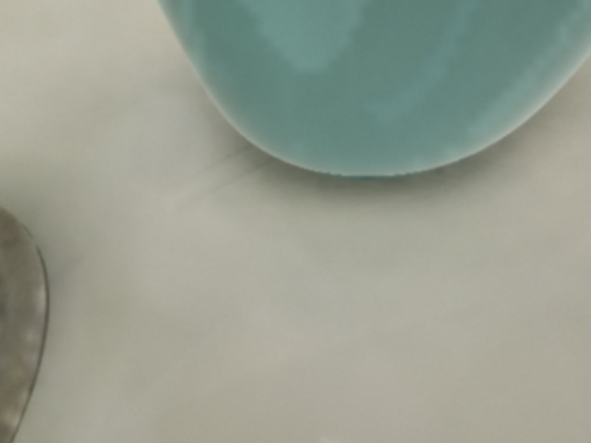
The spot at pixel (282, 239) has a depth from the camera of 3.4 inches.
The 3D distance between the spot at pixel (28, 279) and the spot at pixel (383, 411) comes to 3.1 inches.
The Euclidean distance from the spot at pixel (306, 249) to the spot at pixel (573, 244) measures 1.9 inches.
Along the camera's viewing axis, the spot at pixel (234, 363) is 2.8 inches out.
As the crow flies, the spot at pixel (234, 363) to the spot at pixel (588, 186) is 3.1 inches.
